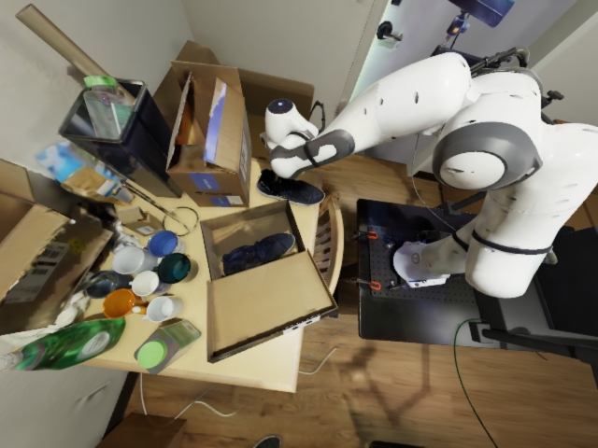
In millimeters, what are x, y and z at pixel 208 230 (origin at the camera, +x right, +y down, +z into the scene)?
(-354, 24, 728)

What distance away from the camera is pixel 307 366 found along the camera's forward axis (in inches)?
51.61

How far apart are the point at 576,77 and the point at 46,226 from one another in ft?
7.668

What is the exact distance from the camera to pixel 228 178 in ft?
1.977

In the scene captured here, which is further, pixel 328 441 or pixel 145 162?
pixel 328 441

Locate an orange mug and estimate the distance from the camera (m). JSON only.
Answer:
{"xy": [130, 305], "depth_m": 0.649}

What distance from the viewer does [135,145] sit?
52.5 cm

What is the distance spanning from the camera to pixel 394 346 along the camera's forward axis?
141.8cm

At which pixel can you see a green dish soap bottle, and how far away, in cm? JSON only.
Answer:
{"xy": [83, 343], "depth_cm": 49.3}

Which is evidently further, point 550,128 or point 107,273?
point 107,273

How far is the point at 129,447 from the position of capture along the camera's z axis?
3.035 feet

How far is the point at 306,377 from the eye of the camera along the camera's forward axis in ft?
4.225

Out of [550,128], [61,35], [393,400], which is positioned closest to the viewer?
[550,128]

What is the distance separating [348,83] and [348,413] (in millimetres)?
2212

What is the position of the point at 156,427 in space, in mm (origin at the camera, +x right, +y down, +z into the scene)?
(-813, 1165, 1056)

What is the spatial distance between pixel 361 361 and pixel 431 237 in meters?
1.097

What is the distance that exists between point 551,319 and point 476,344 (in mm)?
272

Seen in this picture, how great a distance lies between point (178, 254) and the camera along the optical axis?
66.4 centimetres

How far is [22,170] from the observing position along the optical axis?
1.278 feet

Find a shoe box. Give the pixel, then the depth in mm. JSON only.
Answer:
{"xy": [269, 290], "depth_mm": 571}

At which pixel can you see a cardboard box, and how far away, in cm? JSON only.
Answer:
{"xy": [207, 110], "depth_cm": 72.2}
